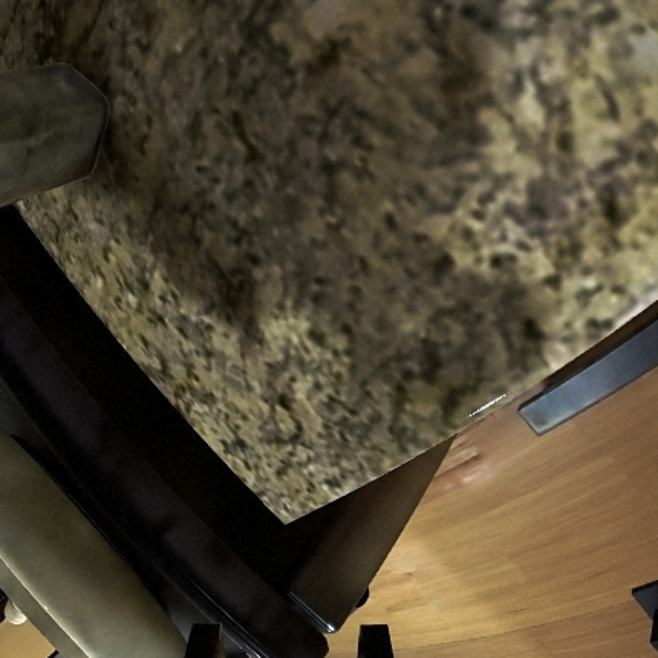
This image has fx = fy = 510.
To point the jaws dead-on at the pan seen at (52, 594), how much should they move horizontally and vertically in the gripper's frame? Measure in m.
left: 0.103, down: 0.037
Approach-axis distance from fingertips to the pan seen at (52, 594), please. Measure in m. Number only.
0.057
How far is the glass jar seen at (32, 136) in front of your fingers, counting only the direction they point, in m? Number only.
0.078
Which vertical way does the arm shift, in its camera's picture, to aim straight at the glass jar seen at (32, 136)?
up
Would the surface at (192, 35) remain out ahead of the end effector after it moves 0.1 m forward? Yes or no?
No
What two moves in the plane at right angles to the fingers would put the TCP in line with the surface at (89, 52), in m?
left: 0.094, up: 0.198
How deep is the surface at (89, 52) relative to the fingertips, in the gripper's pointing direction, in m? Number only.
0.107
